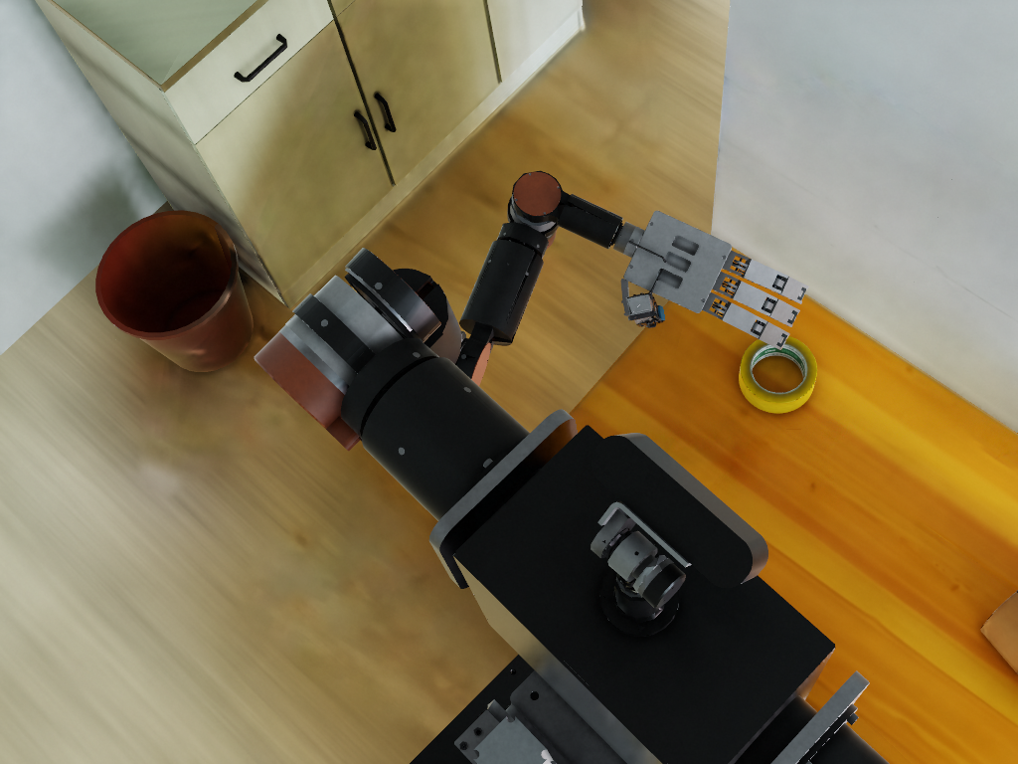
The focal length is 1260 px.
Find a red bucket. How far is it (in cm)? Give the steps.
Pixel: (150, 277)
Edge pixels: (112, 242), (253, 327)
Size in pixels = √((253 - 112)² + (327 - 242)²) = 165 px
True size ≈ 34.6 cm
Depth = focal length · true size / size in pixels = 1260 · 34.6 / 165 = 264.2 cm
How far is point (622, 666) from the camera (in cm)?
111.3
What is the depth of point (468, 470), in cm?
125.5
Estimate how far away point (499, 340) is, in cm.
170.6
